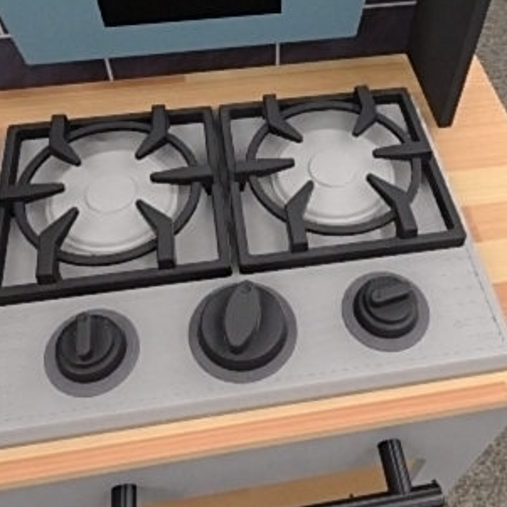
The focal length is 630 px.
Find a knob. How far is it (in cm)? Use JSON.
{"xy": [85, 357], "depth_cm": 30.7}
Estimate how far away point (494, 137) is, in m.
0.450
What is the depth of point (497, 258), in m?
0.385
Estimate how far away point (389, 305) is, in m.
0.333
